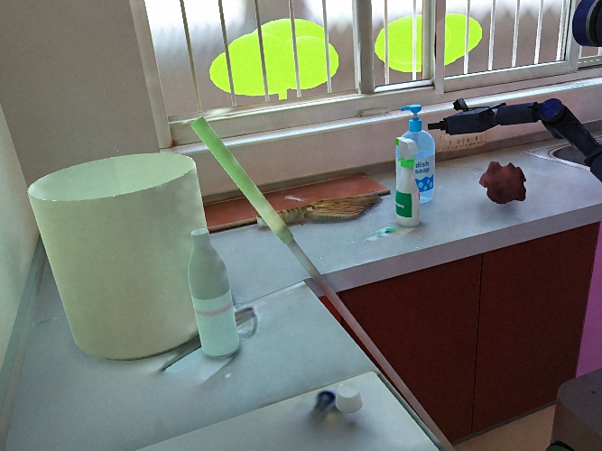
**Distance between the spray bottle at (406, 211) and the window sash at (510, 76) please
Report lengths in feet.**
The straight-line distance between the spray bottle at (406, 211) and the window sash at (510, 76) is 3.4 ft.

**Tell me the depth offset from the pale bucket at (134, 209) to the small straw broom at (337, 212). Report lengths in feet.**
The extra depth of the small straw broom at (337, 212) over the pale bucket at (134, 209) is 2.0 ft.

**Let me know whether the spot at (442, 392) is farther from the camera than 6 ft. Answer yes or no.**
no

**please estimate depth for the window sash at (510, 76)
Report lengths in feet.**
The camera sees the window sash at (510, 76) at a depth of 6.5 ft.

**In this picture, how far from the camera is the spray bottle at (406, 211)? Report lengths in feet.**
The camera sees the spray bottle at (406, 211) at a depth of 4.2 ft.

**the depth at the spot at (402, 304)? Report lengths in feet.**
The distance from the camera to the spot at (402, 304) is 4.1 ft.

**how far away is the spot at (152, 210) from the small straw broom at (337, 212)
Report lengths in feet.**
The direct distance between the small straw broom at (337, 212) and the spot at (152, 210) works out to 2.2 ft.

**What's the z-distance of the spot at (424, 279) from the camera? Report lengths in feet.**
The spot at (424, 279) lies at roughly 4.1 ft from the camera.

